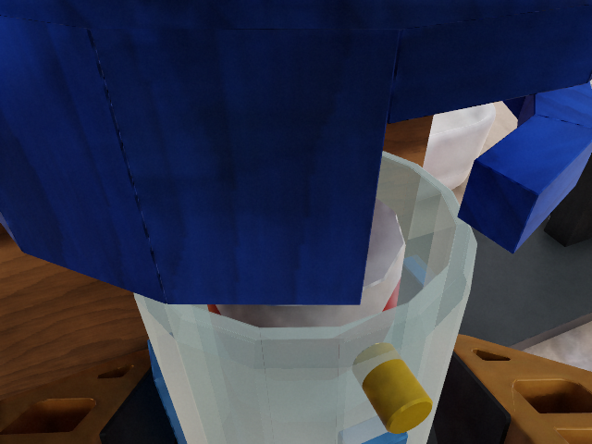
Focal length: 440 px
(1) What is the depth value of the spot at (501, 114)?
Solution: Roughly 30.9 cm.
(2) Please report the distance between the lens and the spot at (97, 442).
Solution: 6.1 cm.
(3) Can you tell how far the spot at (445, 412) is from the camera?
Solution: Maybe 8.4 cm.
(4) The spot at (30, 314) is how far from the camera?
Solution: Roughly 10.4 cm.
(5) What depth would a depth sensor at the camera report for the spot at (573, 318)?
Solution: Roughly 16.0 cm.
